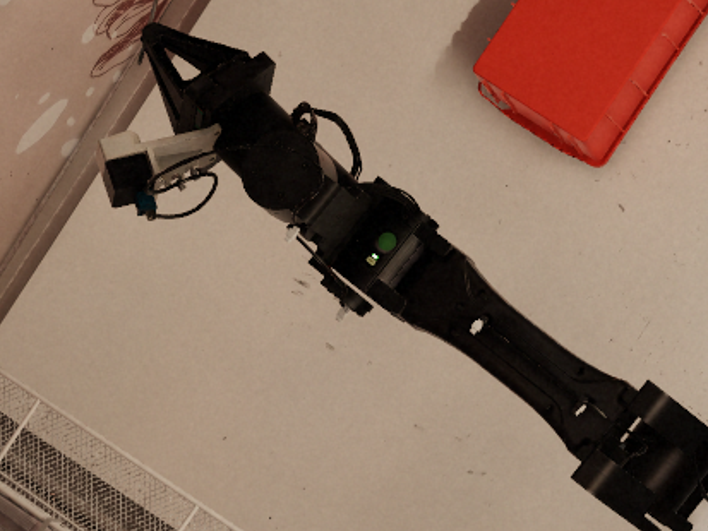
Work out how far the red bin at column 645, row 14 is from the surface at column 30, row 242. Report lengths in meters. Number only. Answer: 0.59
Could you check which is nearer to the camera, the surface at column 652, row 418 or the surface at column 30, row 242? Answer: surface at column 652, row 418
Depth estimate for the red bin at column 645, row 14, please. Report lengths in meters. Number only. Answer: 3.51
